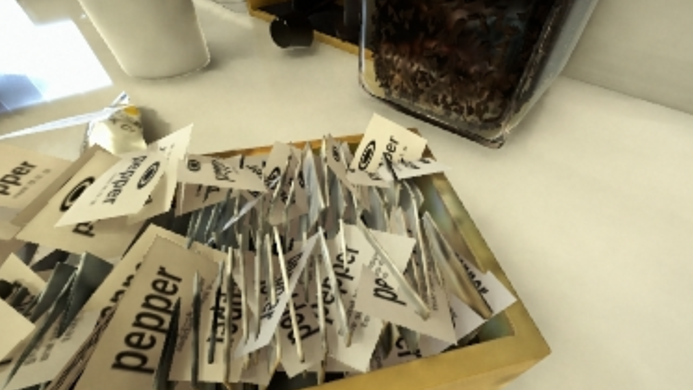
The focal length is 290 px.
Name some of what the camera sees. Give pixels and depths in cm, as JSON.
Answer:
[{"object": "white mug", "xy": [134, 19], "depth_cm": 25.7}]

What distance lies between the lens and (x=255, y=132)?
0.753 ft

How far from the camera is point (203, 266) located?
0.077 meters

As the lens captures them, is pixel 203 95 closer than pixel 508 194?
No

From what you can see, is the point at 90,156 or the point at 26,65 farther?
the point at 26,65

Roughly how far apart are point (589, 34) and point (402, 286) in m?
0.328

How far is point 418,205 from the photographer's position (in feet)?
0.301

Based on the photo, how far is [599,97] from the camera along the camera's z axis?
24.8cm

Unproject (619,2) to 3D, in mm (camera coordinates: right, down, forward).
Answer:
(232, -162, 225)

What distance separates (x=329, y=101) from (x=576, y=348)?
0.764 feet

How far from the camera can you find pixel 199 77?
0.301m

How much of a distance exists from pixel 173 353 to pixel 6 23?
606 millimetres

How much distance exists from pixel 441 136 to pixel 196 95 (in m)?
0.216

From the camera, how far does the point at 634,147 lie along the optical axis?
0.197 m

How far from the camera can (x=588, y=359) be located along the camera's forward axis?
108 millimetres

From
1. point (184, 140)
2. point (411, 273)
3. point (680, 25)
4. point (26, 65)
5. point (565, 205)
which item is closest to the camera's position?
point (411, 273)

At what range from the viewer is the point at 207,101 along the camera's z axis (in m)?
0.266

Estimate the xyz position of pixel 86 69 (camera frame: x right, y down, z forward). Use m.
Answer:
(-0.255, -0.125, 0.319)
